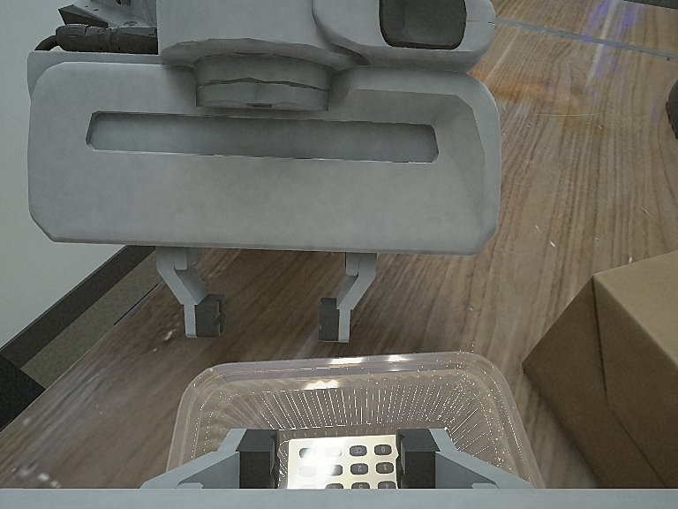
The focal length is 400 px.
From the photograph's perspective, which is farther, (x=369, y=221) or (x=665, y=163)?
(x=665, y=163)

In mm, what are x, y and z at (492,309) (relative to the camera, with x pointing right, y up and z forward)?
(98, -35, 256)

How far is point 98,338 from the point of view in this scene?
119.5cm

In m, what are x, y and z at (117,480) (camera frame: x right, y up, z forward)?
(-0.104, -0.106, 0.188)

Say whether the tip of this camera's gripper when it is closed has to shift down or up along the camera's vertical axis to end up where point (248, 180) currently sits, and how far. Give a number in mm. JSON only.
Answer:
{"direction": "up", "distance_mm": 92}

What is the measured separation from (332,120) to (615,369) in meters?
0.16

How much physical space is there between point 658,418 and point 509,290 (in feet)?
0.40

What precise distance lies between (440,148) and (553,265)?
170mm

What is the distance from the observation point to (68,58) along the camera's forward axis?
168 millimetres

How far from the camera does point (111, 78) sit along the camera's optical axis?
0.514 feet

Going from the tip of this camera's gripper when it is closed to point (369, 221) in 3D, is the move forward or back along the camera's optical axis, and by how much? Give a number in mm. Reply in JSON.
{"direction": "forward", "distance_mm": 43}

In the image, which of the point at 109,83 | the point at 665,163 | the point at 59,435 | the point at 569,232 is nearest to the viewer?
the point at 109,83

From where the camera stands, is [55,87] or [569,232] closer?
[55,87]

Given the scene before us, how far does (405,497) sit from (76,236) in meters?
0.17

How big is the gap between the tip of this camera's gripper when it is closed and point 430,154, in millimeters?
117

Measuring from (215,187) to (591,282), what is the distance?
0.535ft

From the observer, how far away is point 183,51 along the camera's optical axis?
14.4 centimetres

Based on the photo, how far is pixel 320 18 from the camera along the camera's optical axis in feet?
0.44

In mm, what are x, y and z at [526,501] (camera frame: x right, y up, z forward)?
(33, -43, 69)

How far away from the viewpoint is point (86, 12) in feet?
1.74

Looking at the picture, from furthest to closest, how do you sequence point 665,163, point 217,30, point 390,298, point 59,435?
point 665,163
point 390,298
point 59,435
point 217,30

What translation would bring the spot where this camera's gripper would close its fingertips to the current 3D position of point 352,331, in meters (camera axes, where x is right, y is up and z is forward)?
(0.009, 0.014, 0.117)

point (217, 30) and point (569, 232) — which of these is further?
point (569, 232)

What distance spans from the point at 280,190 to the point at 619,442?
181 mm

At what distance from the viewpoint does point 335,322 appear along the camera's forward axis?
0.19m

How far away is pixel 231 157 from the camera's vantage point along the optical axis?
0.16 metres

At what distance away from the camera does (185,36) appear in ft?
0.45
